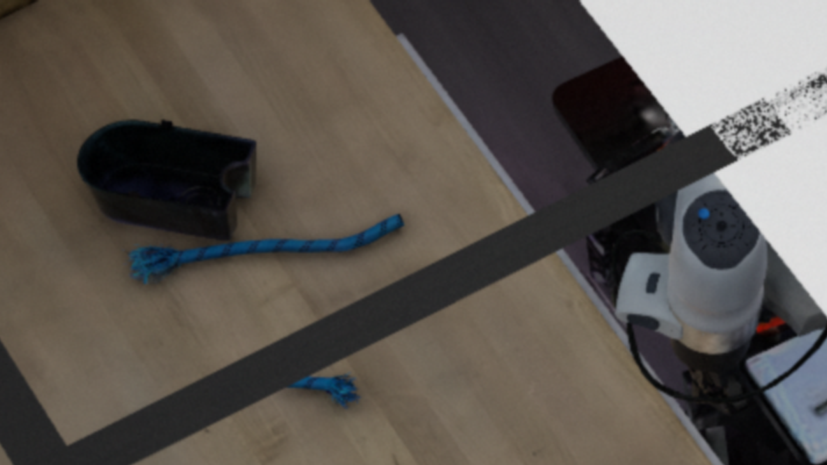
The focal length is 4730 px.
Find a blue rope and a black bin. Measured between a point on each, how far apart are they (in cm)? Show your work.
Blue rope: pixel (151, 260), depth ≈ 468.8 cm
Black bin: pixel (164, 174), depth ≈ 477.8 cm
Offset in the image plane ≈ 9.2 cm
Depth offset = 477.8 - 468.8 = 9.0 cm
Total distance = sqrt(offset in the image plane^2 + depth offset^2) = sqrt(9.2^2 + 9.0^2) = 12.9 cm
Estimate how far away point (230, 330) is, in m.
4.65
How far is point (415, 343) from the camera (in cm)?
461.5
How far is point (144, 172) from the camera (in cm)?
478.2
